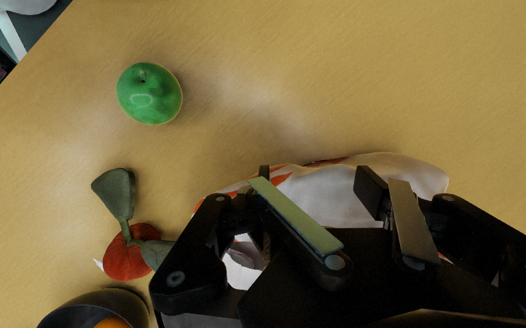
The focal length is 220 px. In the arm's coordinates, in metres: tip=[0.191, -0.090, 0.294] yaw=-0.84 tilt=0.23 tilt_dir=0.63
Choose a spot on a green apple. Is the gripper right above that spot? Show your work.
Green apple: at (157, 89)
Going straight down, the gripper lands at: (283, 149)
Gap right in the picture ≈ -0.165 m
Gap up in the picture ≈ 0.082 m
Picture right, in the arm's axes = (cos(yaw), sin(yaw)) = (cos(-0.84), sin(-0.84)) = (0.667, -0.745)
Picture up, in the arm's axes = (-sin(yaw), cos(yaw)) = (0.745, 0.667)
Move = gap right × picture right + gap up × picture up = -0.165 × (0.667, -0.745) + 0.082 × (0.745, 0.667) = (-0.049, 0.178) m
Goal = tip + move = (0.191, -0.090) + (-0.049, 0.178) = (0.142, 0.088) m
Length of the move = √((-0.049)² + 0.178²) = 0.185 m
Lined up (within 0.02 m)? 0.185 ≥ 0.02, so no
